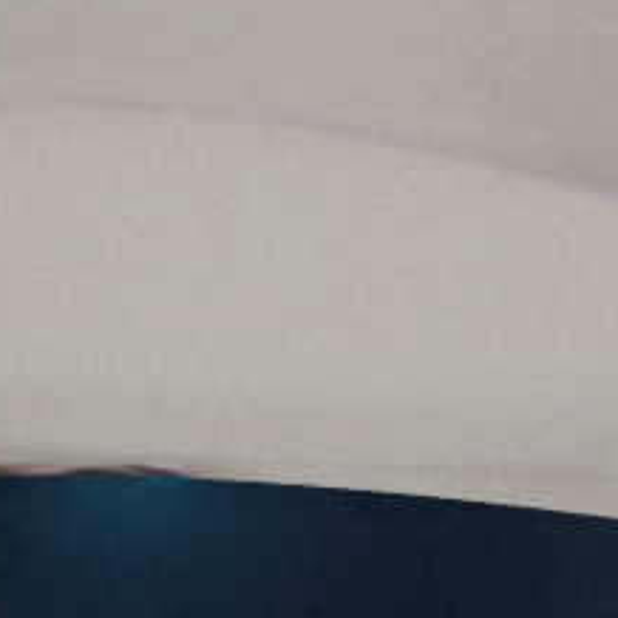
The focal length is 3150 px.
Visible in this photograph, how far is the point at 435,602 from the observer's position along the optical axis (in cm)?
57.2

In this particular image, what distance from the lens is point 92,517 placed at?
57.7 cm

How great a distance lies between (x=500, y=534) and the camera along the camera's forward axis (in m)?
0.58

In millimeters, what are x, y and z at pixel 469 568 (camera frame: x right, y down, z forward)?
(29, 47, 575)

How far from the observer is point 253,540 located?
0.58 m

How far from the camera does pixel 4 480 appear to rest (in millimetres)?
580

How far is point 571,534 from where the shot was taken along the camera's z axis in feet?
1.90

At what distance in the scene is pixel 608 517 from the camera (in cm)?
58.1

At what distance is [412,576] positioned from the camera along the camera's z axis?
1.884 ft

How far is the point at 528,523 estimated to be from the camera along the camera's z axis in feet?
1.90
